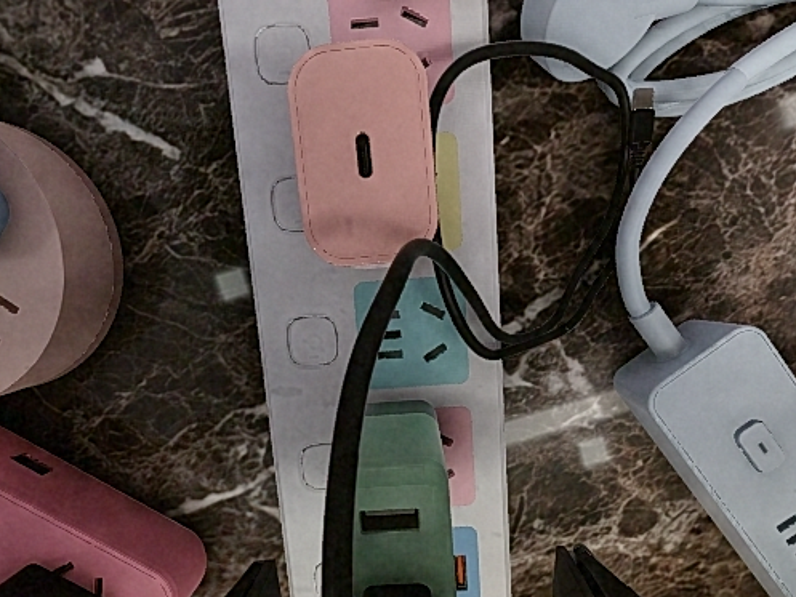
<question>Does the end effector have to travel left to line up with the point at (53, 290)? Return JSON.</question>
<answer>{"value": true}</answer>
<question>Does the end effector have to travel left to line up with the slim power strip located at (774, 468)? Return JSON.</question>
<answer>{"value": false}</answer>
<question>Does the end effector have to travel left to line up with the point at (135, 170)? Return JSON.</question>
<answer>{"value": true}</answer>
